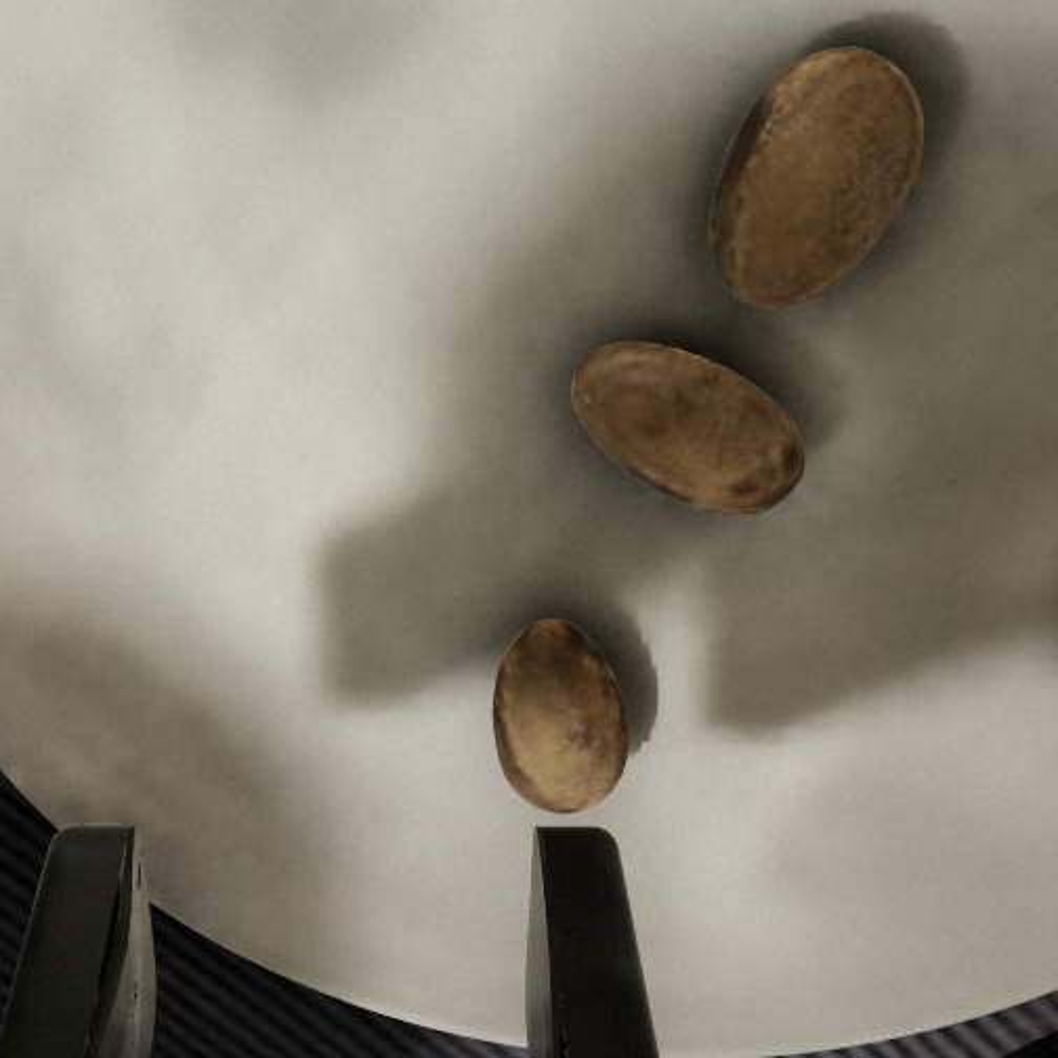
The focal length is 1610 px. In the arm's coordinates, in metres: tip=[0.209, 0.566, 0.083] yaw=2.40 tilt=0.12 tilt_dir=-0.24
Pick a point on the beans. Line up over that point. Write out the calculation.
Beans: at (823, 196)
Spot straight below the gripper: (370, 706)
Gap right in the picture ~ 0.035 m
Gap up in the picture ~ 0.059 m
Picture right, in the arm's axes = (cos(yaw), sin(yaw)) = (cos(2.40), sin(2.40)) = (-0.737, 0.675)
Picture up, in the arm's axes = (-sin(yaw), cos(yaw)) = (-0.675, -0.737)
Move = gap right * picture right + gap up * picture up = 0.035 * (-0.737, 0.675) + 0.059 * (-0.675, -0.737) = (-0.066, -0.020) m
New position = tip + move = (0.209, 0.566) + (-0.066, -0.020) = (0.143, 0.546) m
Distance to move = sqrt((-0.066)**2 + (-0.020)**2) = 0.069 m
Lined up before the move (within 0.02 m)? 0.069 >= 0.02, so no
